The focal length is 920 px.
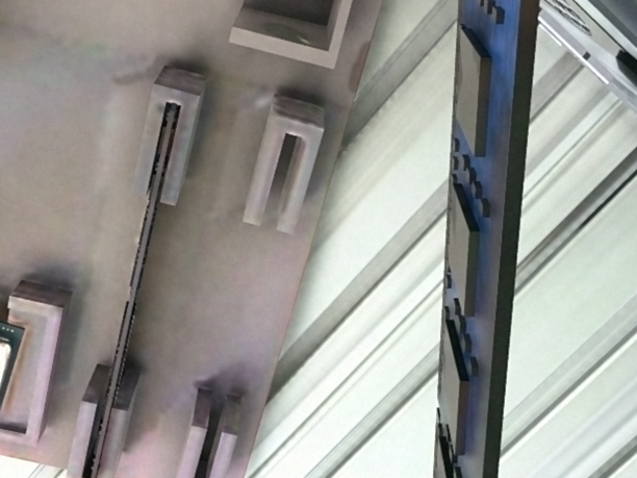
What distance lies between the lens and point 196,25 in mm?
273

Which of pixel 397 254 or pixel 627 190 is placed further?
pixel 397 254

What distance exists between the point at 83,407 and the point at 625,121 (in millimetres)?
198

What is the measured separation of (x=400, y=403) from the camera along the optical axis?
340 millimetres

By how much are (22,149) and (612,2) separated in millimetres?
223

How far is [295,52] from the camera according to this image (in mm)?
239

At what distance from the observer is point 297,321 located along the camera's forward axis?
32.2 centimetres

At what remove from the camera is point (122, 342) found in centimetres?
28.1

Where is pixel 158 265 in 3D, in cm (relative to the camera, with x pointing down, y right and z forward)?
(0.9, -5.3, 30.5)

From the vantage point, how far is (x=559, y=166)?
0.982ft

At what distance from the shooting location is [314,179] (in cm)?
29.3

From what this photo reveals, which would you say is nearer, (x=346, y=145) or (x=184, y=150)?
(x=184, y=150)

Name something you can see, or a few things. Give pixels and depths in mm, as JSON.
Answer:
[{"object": "dark memory module", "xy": [106, 408], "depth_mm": 290}]

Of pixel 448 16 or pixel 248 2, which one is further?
pixel 448 16

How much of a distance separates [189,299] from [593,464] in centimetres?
16.5

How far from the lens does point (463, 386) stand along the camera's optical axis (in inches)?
3.32

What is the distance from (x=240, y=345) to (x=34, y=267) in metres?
0.074

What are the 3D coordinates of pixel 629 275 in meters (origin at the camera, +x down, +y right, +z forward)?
(0.013, 0.107, 0.315)
